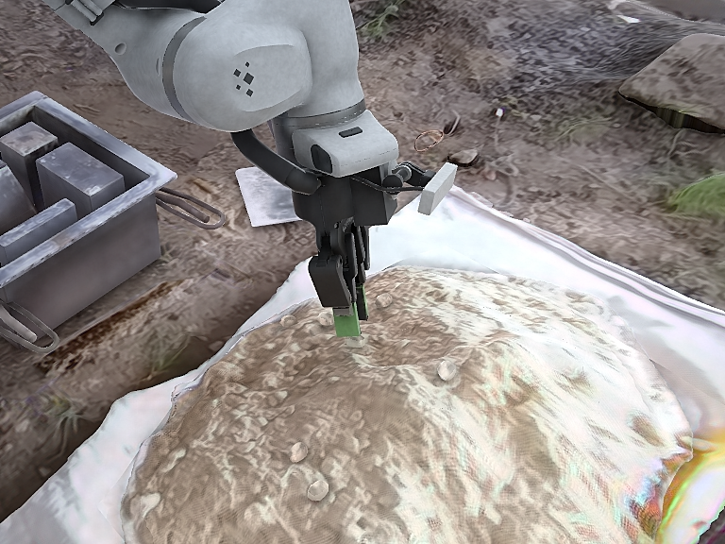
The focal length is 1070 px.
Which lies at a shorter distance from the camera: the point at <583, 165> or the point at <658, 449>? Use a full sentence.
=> Between the point at <583, 165> and the point at <658, 449>, the one closer to the camera is the point at <658, 449>.
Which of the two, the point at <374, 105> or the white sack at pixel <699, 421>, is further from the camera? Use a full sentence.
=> Checking the point at <374, 105> against the white sack at pixel <699, 421>, the farther from the camera turns out to be the point at <374, 105>.
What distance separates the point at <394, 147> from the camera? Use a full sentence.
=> The range from the camera to the point at <394, 147> is 93.0 cm.
